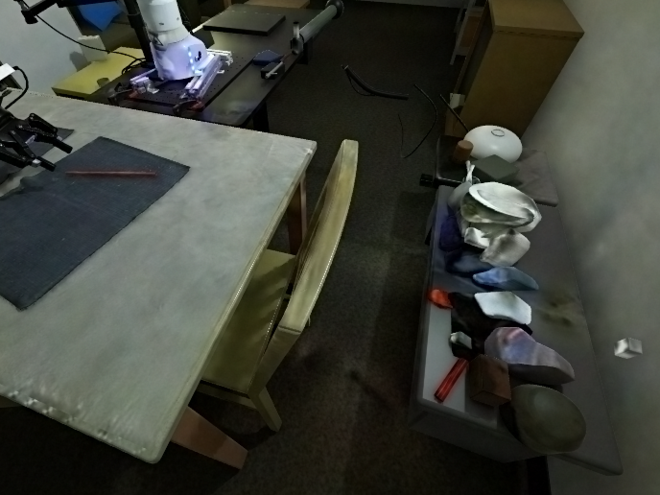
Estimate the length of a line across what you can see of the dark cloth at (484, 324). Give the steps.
Actual size: about 16.9 cm
Opposite edges: (450, 327), (517, 322)
Size in the image = sqrt((517 - 450)^2 + (327 - 322)^2) = 67 px
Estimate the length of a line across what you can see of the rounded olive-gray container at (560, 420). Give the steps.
Actual size: about 13.3 cm
Opposite edges: (524, 445), (564, 395)
Size in the image = sqrt((564 - 524)^2 + (445 - 395)^2) = 64 px
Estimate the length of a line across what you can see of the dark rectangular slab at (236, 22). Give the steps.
Actual size: about 34.9 cm
Opposite edges: (210, 20), (278, 26)
Size in the image = sqrt((278 - 210)^2 + (26 - 20)^2) = 68 px
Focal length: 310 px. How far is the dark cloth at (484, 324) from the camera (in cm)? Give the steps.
Depth = focal length * actual size / size in the image = 310 * 16.9 / 67 = 78.2 cm
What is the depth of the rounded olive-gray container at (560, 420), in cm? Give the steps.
Depth = focal length * actual size / size in the image = 310 * 13.3 / 64 = 64.4 cm
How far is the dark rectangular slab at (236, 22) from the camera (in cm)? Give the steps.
Depth = focal length * actual size / size in the image = 310 * 34.9 / 68 = 159.1 cm
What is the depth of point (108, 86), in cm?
115.0
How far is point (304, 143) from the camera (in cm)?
86.0
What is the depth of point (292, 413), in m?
1.089
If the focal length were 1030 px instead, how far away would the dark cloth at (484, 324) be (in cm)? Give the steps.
Depth = focal length * actual size / size in the image = 1030 * 16.9 / 67 = 259.8 cm
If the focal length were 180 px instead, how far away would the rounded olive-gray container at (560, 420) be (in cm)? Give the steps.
Depth = focal length * actual size / size in the image = 180 * 13.3 / 64 = 37.4 cm
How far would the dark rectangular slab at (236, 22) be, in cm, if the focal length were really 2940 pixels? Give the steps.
Depth = focal length * actual size / size in the image = 2940 * 34.9 / 68 = 1508.9 cm
